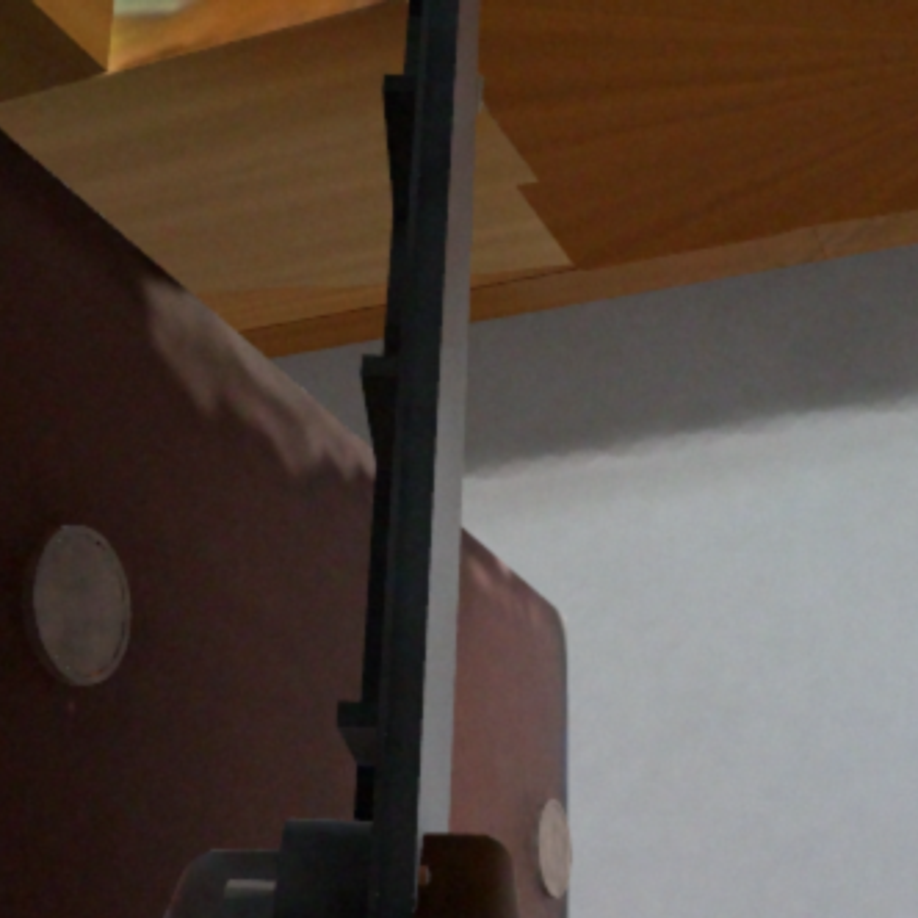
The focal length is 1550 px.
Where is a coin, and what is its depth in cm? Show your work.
Position in the image: (81, 601)
Opposite edges: (76, 525), (76, 685)
Size in pixels = 685 - 525 = 160 px
True size ≈ 2.0 cm
Depth = focal length × true size / size in pixels = 1550 × 2.0 / 160 = 19.4 cm
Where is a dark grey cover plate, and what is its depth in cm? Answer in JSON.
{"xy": [402, 736], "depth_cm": 6.9}
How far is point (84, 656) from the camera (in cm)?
19.7
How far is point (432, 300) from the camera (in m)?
0.08
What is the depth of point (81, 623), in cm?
19.7
